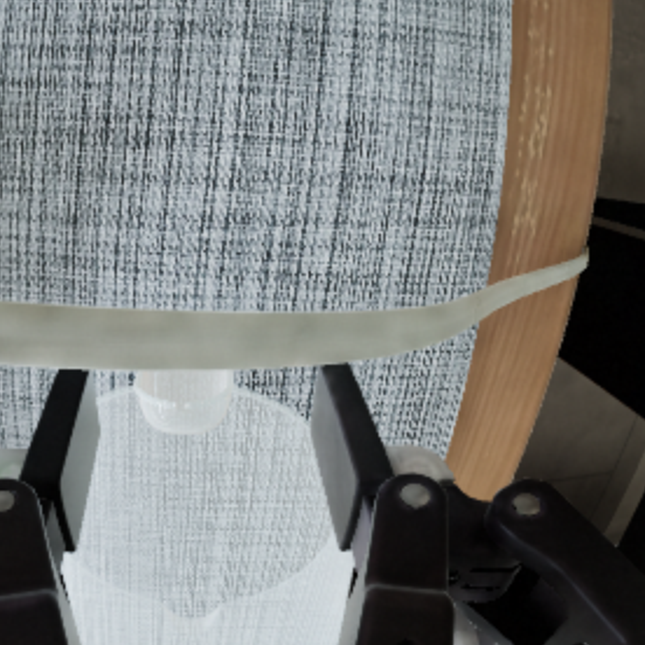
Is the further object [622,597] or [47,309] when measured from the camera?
[622,597]

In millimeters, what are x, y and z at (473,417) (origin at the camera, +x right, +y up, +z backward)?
(67, -44, -238)

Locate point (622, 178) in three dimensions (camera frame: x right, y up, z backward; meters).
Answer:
(0.591, 0.235, -0.933)

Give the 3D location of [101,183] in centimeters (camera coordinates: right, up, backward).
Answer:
(-7.4, 4.6, -16.9)

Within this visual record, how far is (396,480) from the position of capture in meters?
0.089

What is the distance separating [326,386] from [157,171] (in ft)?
0.332

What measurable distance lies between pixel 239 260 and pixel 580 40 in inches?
6.55

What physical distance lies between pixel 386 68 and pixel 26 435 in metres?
0.197

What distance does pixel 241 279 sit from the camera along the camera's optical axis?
19.1cm

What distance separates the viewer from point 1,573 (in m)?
0.061

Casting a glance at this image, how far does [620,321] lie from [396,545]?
12.18 inches

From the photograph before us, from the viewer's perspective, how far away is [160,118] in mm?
165

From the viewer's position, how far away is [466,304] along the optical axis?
9.3 centimetres

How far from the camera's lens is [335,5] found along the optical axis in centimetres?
16.5

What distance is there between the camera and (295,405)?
0.706 feet

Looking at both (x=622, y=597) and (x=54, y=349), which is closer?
(x=54, y=349)

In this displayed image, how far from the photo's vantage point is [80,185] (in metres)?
0.167

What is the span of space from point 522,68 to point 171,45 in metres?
0.134

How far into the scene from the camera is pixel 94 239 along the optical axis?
17.5cm

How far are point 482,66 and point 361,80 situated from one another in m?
0.049
